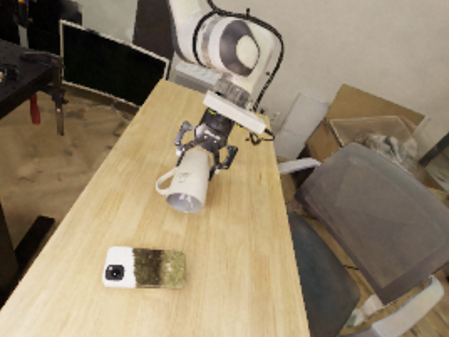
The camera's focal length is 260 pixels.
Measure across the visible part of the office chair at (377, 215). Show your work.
Physical span ~ 59.2 cm
Edges: (364, 146), (400, 335)
Span in the image = sqrt((400 - 364)**2 + (335 - 146)**2) = 192 px
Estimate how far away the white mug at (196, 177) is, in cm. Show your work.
Physical span ~ 13.4 cm
Edges: (169, 205), (211, 163)
Span in the image = sqrt((211 - 169)**2 + (205 - 163)**2) = 59 px
Depth = focal length * physical span / span in the image = 260 * 13.4 / 59 = 59.1 cm
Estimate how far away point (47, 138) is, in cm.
160.7
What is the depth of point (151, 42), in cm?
194.0
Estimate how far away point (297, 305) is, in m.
0.537
